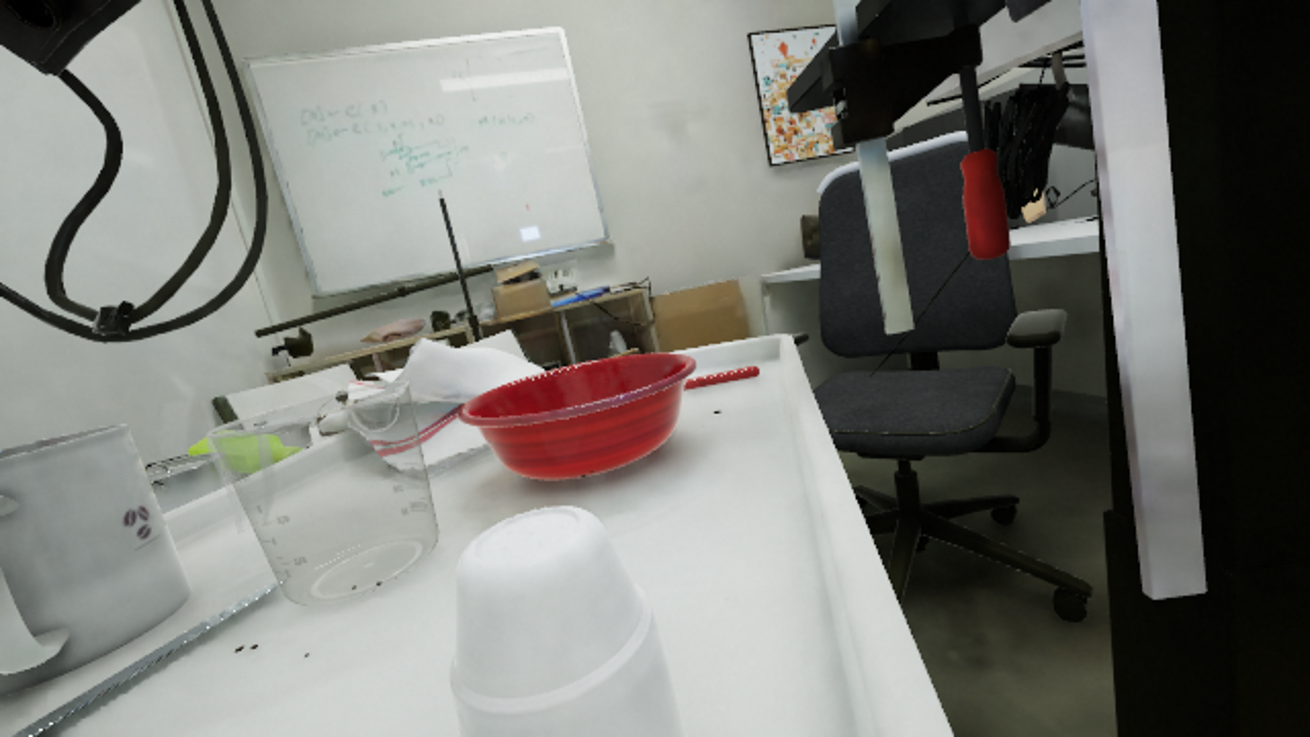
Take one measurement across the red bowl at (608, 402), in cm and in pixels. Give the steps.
Physical size: about 12.4 cm
Opposite edges: (485, 441), (681, 398)
Size in the image = sqrt((681 - 485)^2 + (441 - 398)^2) = 201 px
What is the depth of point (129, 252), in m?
1.34
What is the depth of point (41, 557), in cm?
22.0
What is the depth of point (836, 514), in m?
0.18
